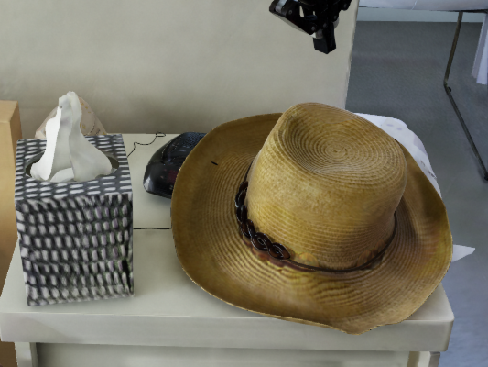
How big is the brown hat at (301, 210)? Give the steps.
True size ≈ 30.6 cm
Edges: (175, 179), (453, 249)
Size in pixels = √((453 − 175)² + (249 − 179)²) = 287 px
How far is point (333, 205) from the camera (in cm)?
80.8
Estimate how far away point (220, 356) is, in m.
0.895
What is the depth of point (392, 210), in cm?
83.8
